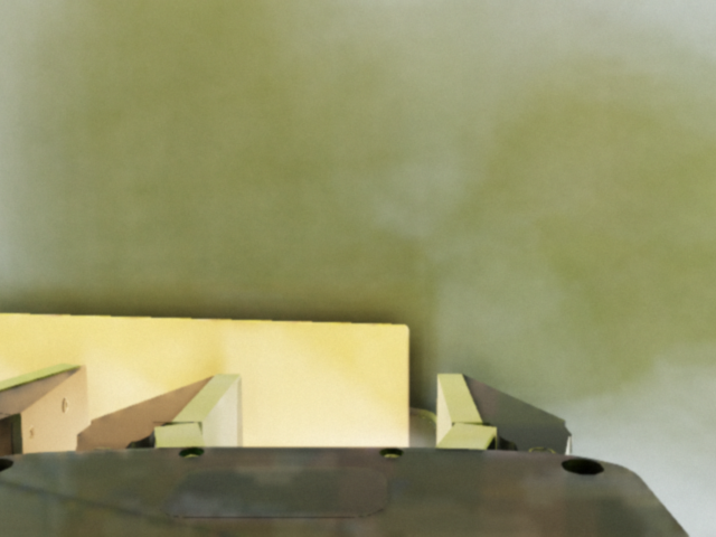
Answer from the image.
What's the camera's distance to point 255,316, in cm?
20.2 cm

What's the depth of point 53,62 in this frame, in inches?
8.2 in

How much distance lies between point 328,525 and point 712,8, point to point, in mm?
163 mm

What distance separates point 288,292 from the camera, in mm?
199 mm

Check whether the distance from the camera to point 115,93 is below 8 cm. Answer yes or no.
No

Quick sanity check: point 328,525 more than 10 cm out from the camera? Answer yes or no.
No

